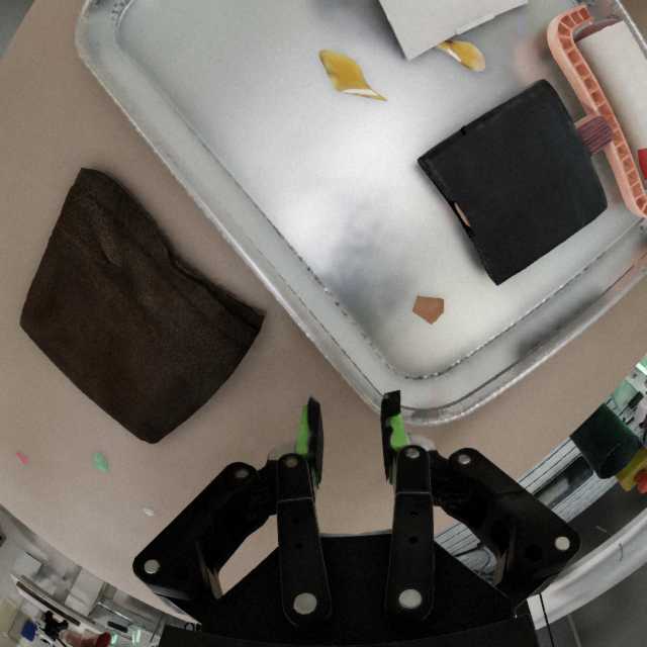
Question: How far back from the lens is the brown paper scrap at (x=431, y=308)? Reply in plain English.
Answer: It's roughly 188 millimetres from the lens.

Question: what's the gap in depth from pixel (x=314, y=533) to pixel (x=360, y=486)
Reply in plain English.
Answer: My estimate is 170 millimetres.

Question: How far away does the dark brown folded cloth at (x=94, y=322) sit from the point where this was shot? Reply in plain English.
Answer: Estimated at 195 millimetres.

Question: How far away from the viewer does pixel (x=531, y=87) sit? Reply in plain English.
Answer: About 117 millimetres from the camera.

